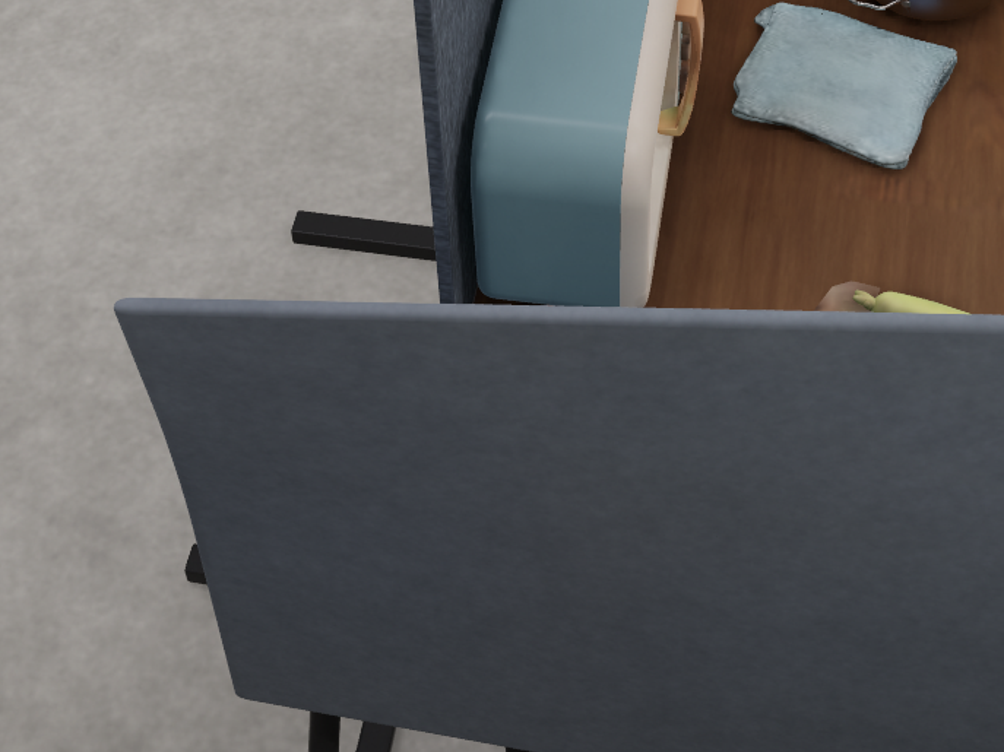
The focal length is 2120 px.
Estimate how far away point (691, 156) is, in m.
1.29
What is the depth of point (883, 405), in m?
1.01
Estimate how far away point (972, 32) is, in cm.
133.3
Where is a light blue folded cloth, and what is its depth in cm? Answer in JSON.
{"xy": [870, 105], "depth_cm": 129.0}
